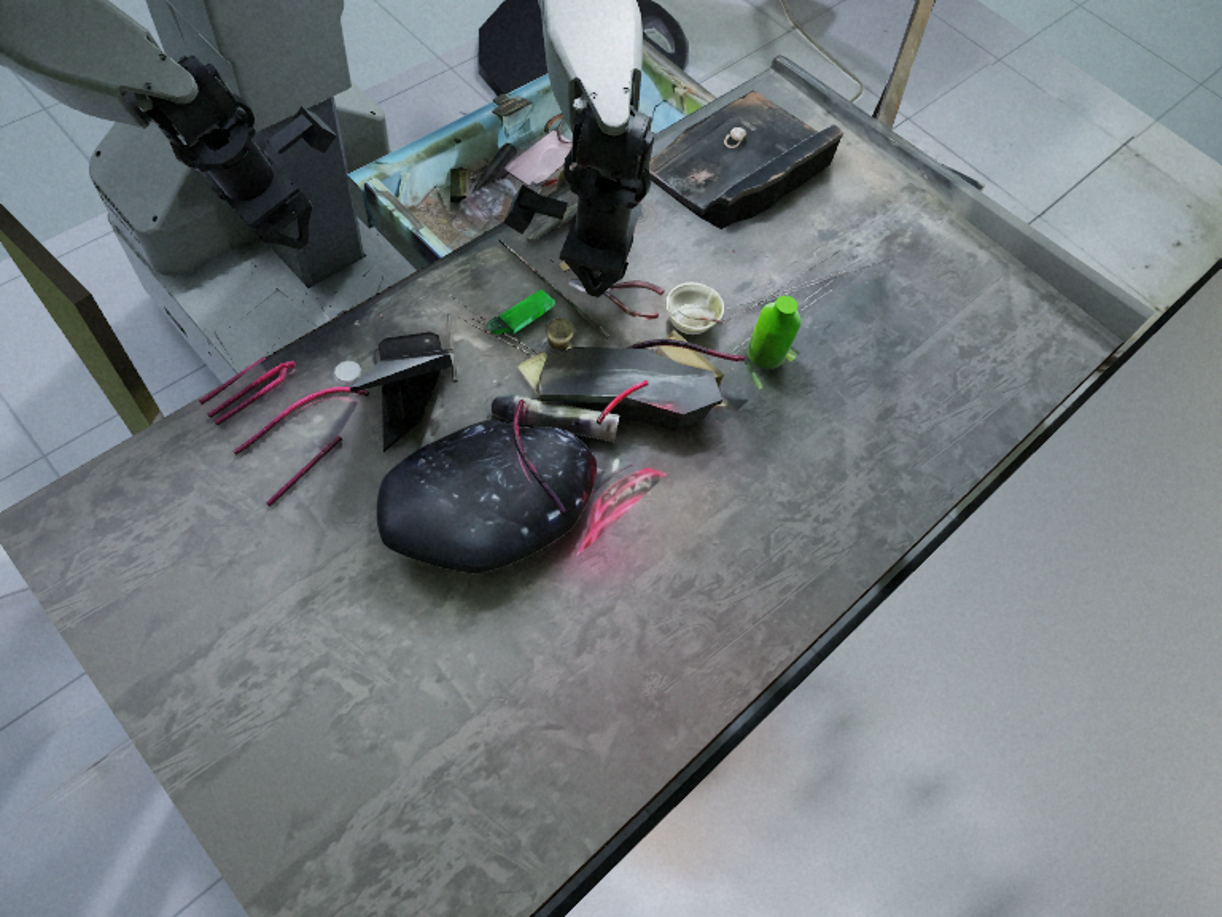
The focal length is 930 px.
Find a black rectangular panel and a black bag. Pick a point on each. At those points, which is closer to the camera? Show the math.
Black rectangular panel: pixel (409, 394), depth ≈ 99.9 cm
Black bag: pixel (471, 500), depth ≈ 90.4 cm
Depths: 90.4 < 99.9
Closer to the camera: black bag
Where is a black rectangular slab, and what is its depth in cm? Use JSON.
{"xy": [731, 185], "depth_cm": 118.4}
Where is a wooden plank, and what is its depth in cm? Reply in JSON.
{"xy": [105, 354], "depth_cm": 94.5}
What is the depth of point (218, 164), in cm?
93.2
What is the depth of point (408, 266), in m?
1.661
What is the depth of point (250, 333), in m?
1.558
